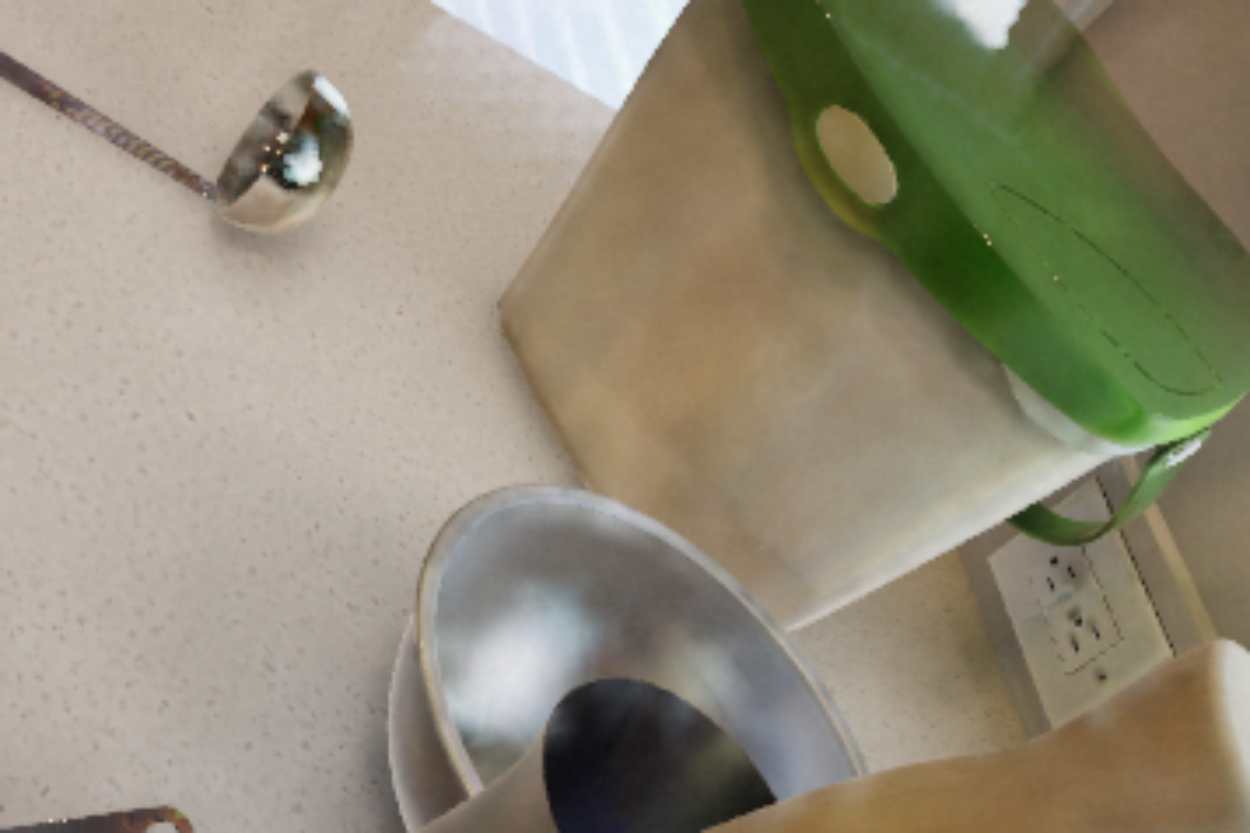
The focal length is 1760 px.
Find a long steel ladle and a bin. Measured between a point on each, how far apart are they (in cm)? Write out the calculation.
Long steel ladle: at (292, 145), depth: about 66.0 cm
Bin: at (775, 292), depth: about 67.4 cm
Offset across the image: about 19.0 cm
Depth offset = 67.4 - 66.0 = 1.4 cm
Distance = sqrt(offset across the image^2 + depth offset^2) = sqrt(19.0^2 + 1.4^2) = 19.1 cm
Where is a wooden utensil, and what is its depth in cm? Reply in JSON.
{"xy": [1062, 813], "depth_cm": 34.2}
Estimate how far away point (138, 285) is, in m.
0.646
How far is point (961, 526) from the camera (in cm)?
68.1
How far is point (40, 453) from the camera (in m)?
0.567
